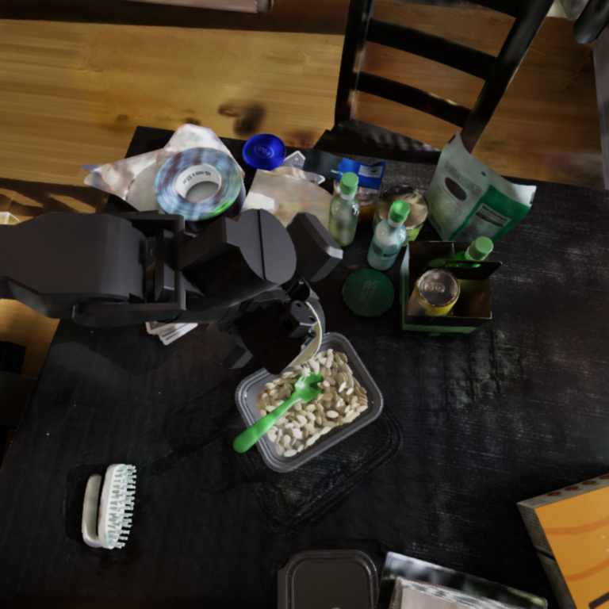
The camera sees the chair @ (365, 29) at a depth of 36 inches.
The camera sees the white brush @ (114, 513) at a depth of 21 inches.
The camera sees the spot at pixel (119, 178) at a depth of 29 inches.
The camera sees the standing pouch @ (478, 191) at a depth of 22 inches.
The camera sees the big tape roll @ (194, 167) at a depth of 28 inches.
